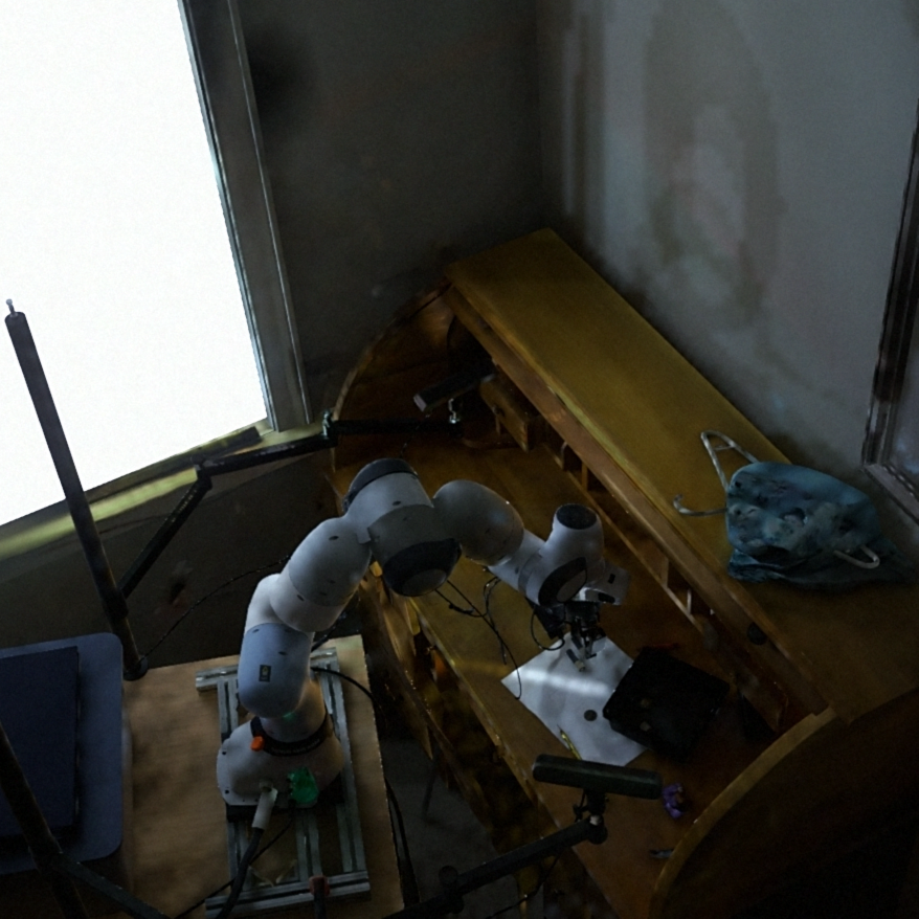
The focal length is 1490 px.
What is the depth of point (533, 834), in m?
2.860
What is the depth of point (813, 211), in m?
2.269
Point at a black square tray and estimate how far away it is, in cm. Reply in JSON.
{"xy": [685, 708], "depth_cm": 268.1}
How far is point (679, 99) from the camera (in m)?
2.505
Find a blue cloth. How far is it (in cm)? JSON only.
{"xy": [779, 497], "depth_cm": 234.7}
